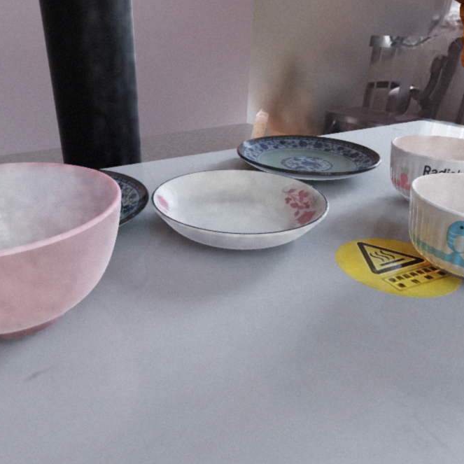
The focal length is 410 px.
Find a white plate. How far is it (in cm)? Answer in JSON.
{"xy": [204, 211], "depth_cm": 43.2}
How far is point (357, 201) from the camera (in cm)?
47.6
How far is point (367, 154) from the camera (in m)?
0.588
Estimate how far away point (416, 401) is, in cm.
21.9
